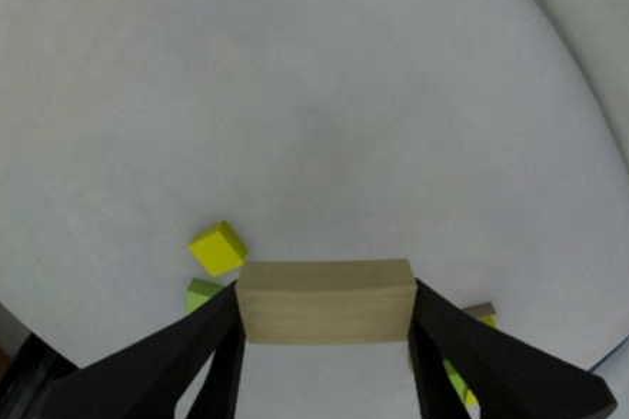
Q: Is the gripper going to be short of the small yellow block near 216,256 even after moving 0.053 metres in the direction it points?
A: Yes
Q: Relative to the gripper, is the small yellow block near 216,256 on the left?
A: Yes
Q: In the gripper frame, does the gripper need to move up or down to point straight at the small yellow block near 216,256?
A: Down
